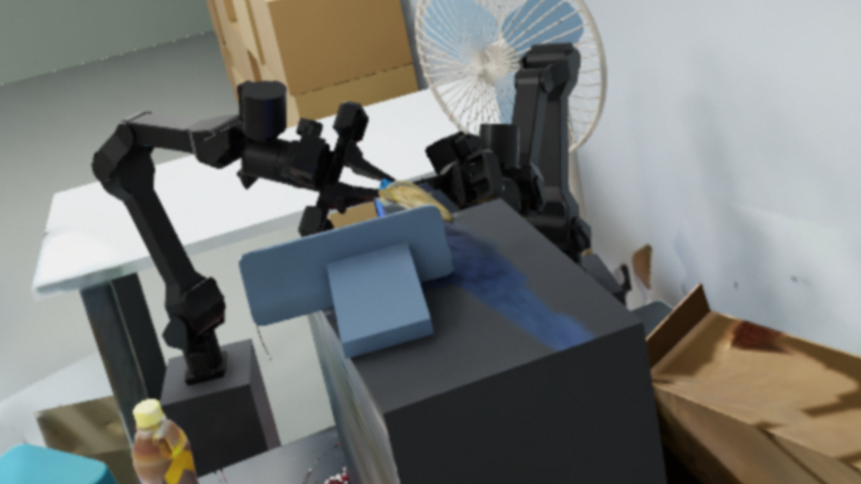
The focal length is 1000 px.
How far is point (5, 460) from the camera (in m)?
1.953
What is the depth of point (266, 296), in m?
0.909
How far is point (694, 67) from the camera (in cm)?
170.8
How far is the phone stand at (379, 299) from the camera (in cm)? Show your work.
Physical size ≈ 7.6 cm
Endpoints: (335, 311), (420, 288)
Apparent size = sqrt((420 - 335)^2 + (311 - 288)^2) = 88 px
Distance from the camera = focal length * physical size / apparent size = 1000 * 7.6 / 88 = 86.4 cm
